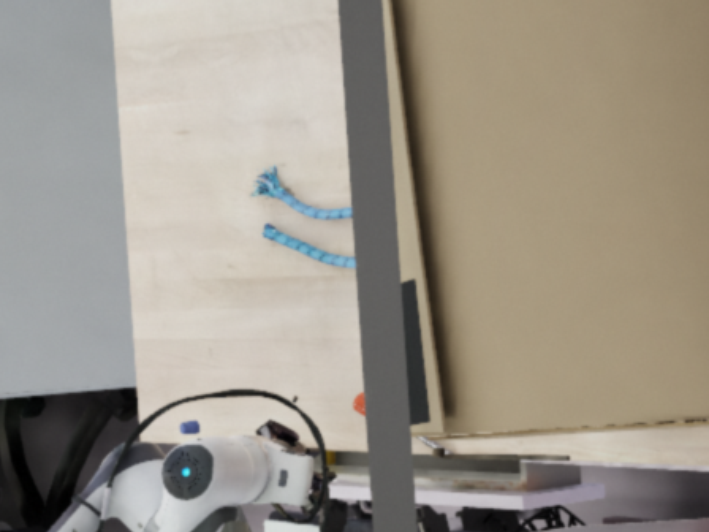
Calculate the distance from pixel [173, 415] to pixel [345, 494]. Measure in feet. A rough figure will do.

1 ft

Estimate the camera's range to pixel [345, 494]. Measure in feet. A rough figure will do.

15 ft

Between the blue rope at [312, 250] and pixel [3, 116], what's the distance? Measure in feet. A rough figure will do.

6 ft

What's the depth of pixel [3, 116] in this frame? Measure in feet. A rough figure will do.

20 ft

Can you measure pixel [706, 78] to pixel [269, 277]? Measure in feet. A rough figure will do.

4 ft

How far does the camera sit from the blue rope at [312, 250]? Measure in feet. A rough figure will do.

15 ft

